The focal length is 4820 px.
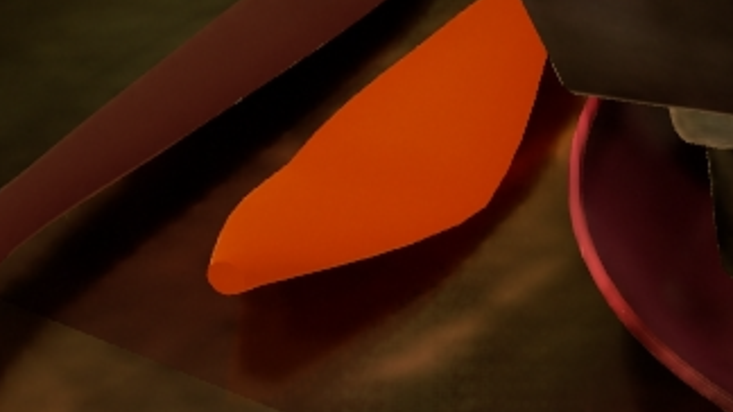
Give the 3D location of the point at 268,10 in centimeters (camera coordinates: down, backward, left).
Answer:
(-3.0, -72.8, 1.5)

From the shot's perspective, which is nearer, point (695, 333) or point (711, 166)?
point (711, 166)

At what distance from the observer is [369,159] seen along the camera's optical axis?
0.691 meters

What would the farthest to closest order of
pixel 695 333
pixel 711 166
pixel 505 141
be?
1. pixel 505 141
2. pixel 695 333
3. pixel 711 166

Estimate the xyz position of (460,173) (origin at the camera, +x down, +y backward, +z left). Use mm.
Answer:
(-5, -686, -13)

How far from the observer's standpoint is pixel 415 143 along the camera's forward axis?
2.270 feet

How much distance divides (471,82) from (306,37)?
1.27 inches

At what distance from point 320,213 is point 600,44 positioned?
0.589 ft

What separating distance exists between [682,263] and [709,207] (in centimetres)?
1.7

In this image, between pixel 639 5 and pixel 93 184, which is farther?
pixel 93 184

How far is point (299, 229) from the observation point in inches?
26.20

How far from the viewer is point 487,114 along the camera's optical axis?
69.5cm

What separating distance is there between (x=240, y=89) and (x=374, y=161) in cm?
2.8

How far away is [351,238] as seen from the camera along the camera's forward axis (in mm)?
665

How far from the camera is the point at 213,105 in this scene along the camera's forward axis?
70.3 centimetres

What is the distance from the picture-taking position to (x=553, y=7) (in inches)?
19.39

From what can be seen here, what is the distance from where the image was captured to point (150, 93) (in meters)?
0.704

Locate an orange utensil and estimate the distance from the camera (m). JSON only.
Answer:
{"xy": [306, 216], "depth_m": 0.670}
